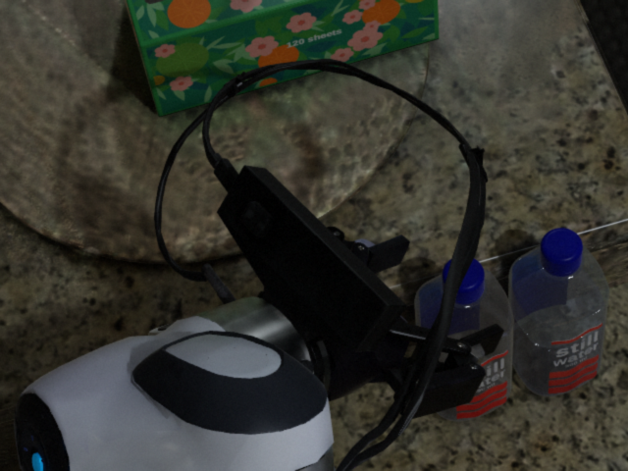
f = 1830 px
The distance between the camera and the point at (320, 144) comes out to 138 cm.
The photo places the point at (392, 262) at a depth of 125 cm.
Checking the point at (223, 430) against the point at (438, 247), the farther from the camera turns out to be the point at (438, 247).
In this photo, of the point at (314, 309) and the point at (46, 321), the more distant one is the point at (46, 321).
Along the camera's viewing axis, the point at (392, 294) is 106 cm out.
